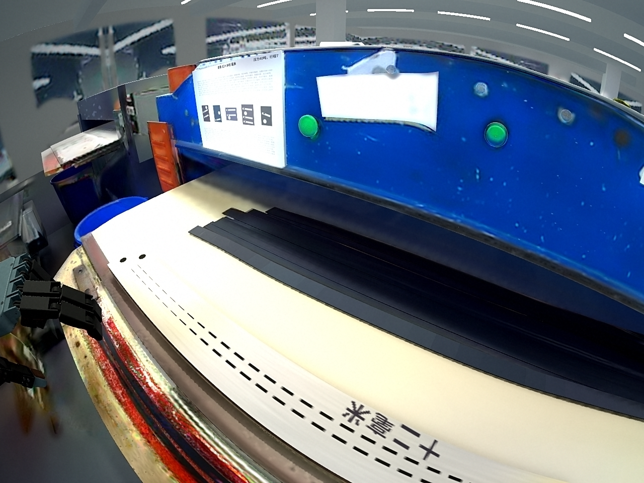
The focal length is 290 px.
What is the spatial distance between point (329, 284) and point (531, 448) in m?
0.369

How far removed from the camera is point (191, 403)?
11.15 inches

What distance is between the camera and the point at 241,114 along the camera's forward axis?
50.8cm

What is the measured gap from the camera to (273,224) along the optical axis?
1.872 feet

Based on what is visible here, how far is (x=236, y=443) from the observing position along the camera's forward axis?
0.777 feet

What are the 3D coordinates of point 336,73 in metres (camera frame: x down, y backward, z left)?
(-0.243, -0.365, -0.021)

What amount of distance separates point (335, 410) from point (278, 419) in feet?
0.187

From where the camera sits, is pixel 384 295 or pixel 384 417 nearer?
pixel 384 417

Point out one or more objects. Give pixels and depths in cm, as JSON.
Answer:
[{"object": "long black strip", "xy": [594, 397], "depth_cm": 22.3}]

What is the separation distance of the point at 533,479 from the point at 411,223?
513 millimetres

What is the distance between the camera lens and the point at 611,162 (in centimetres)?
19.8

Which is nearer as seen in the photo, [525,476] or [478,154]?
[525,476]

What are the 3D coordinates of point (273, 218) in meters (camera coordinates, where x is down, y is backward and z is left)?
(-0.048, -0.594, 0.101)

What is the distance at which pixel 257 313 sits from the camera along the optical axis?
38.8cm

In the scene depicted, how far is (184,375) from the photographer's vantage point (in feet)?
0.979

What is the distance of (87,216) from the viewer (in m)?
1.344

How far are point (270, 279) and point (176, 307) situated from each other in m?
0.153
